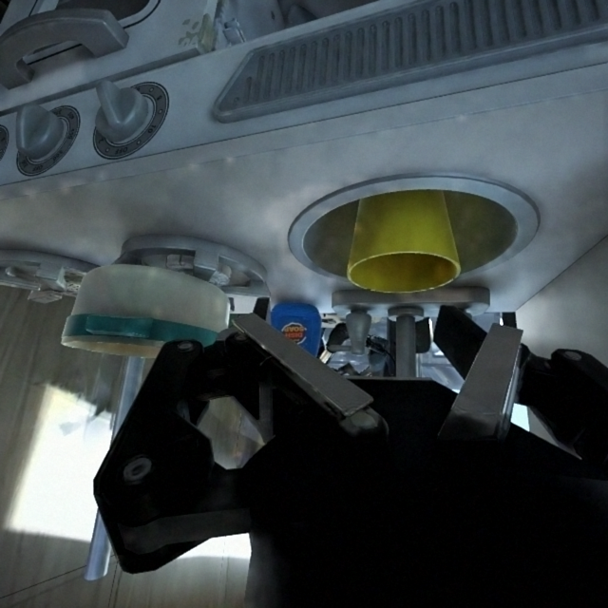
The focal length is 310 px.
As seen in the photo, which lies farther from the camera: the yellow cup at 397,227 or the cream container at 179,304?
That would be the cream container.

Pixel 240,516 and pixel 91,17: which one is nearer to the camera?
Closer: pixel 240,516

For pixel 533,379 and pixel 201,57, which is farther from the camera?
Pixel 201,57, it's more distant.

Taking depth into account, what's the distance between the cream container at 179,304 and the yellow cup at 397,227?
0.160m

